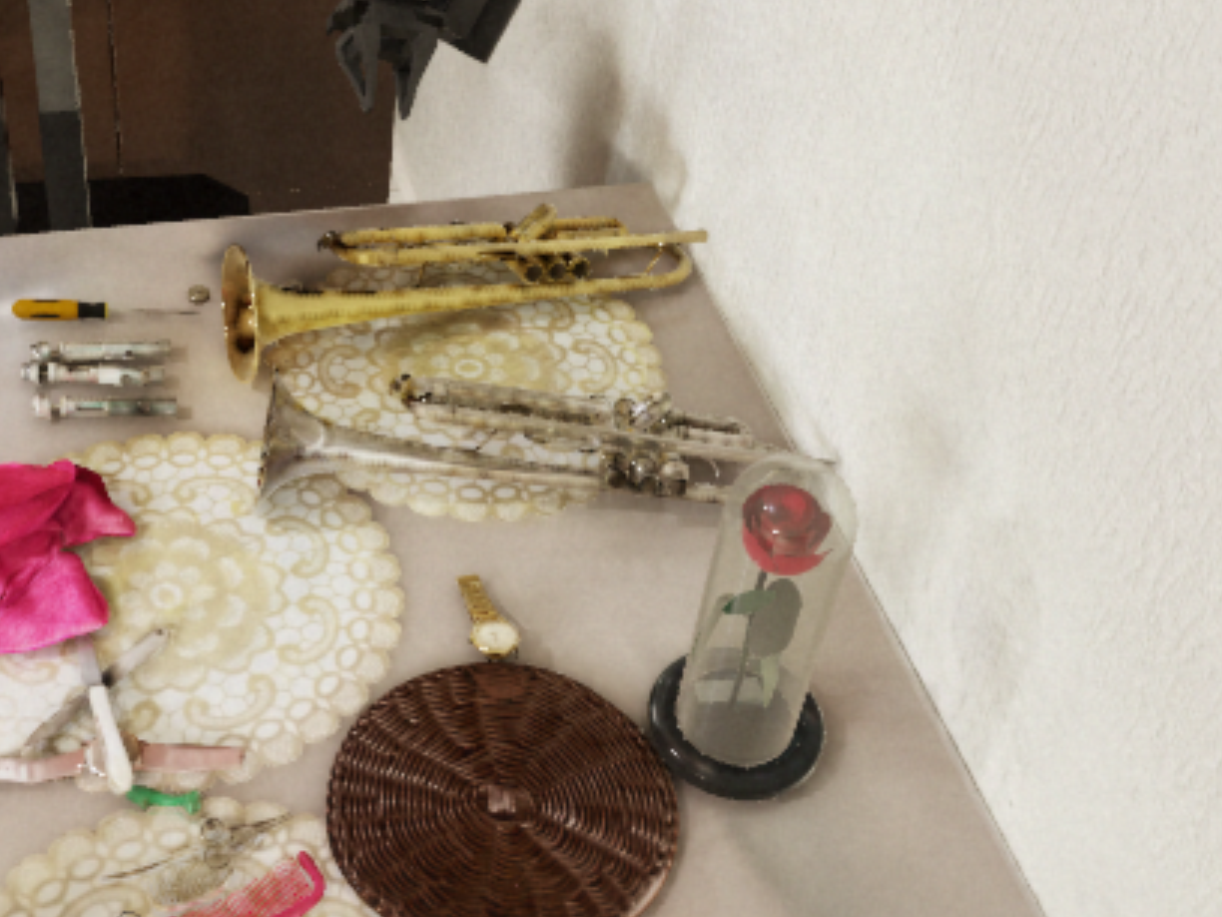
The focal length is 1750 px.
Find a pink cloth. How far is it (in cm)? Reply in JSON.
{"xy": [19, 507], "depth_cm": 137.3}
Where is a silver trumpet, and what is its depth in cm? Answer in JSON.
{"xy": [708, 439], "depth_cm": 150.0}
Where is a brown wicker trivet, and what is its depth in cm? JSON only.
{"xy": [561, 837], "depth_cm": 122.8}
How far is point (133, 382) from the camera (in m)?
1.533
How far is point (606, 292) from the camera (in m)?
1.662
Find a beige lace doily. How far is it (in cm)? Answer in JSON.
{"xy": [271, 657], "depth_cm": 133.1}
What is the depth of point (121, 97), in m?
2.711
